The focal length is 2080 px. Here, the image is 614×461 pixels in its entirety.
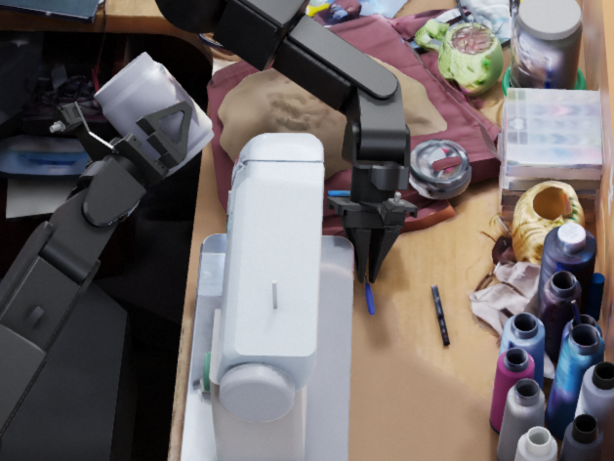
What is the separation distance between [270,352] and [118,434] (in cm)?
97.6

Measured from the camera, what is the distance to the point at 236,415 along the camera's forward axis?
2236 millimetres

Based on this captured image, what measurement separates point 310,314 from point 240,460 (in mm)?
218

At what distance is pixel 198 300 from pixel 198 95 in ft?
3.380

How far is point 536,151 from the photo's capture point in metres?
2.607

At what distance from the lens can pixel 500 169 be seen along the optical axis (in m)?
2.707

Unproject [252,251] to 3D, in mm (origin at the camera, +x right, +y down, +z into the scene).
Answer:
(-60, 23, 2289)

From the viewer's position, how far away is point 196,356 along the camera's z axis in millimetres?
2458

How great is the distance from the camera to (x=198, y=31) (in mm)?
2620

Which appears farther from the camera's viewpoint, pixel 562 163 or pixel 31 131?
pixel 31 131

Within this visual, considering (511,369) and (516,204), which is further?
(516,204)

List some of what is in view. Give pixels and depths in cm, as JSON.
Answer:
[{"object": "white sewing machine", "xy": [249, 396], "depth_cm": 220.8}, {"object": "translucent organizer box", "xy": [536, 130], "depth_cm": 263.2}, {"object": "dark thread cone", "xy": [584, 430], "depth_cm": 231.5}, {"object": "green textured container", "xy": [461, 50], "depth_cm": 277.7}]

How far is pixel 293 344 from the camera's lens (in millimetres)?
2204

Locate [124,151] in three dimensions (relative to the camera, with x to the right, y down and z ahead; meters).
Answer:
(-0.208, -0.089, 2.366)

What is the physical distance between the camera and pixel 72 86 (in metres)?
3.117

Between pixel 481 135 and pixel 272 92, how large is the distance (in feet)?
0.921

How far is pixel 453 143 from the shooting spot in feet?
8.870

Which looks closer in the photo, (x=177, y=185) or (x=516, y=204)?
(x=516, y=204)
